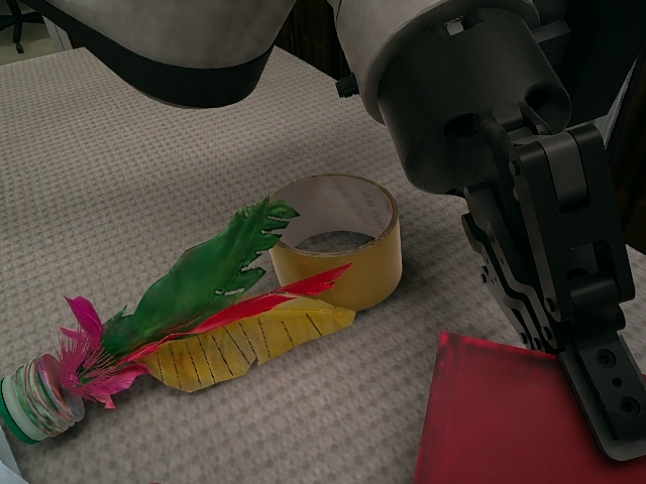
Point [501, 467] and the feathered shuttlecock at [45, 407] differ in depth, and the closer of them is point [501, 467].
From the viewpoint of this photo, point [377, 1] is 0.222 m away.
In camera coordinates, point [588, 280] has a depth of 0.163 m.
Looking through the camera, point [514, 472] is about 0.175 m away.
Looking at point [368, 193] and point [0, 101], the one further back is point [0, 101].
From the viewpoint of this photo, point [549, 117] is 0.208 m away.
